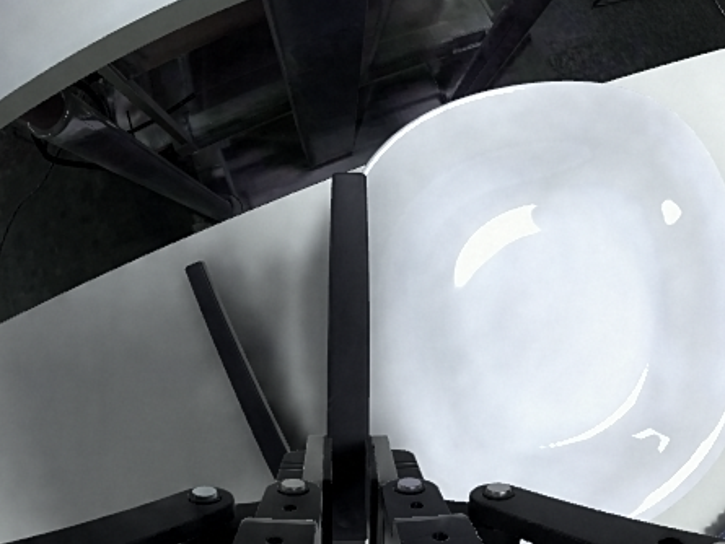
Query: Tell me the distance between the camera and the spot at 497,365. Measure in cm.
Result: approx. 21.2 cm
Query: Please report the distance between the lens and the spot at 355,326. Measure in cm.
Result: approx. 13.2 cm
Query: Which object has the greater depth, the spot at 380,175 or the spot at 608,324?
Result: the spot at 608,324
Query: If I'm looking through this camera, how far away is the spot at 272,285 (cm)?
Result: approx. 21.3 cm
Query: Could you estimate how far the spot at 238,491 is from the camera (cm)?
Result: approx. 21.0 cm
Query: how far away is the spot at 621,160 from the camera in this shot
Measure in cm.
Result: approx. 20.0 cm
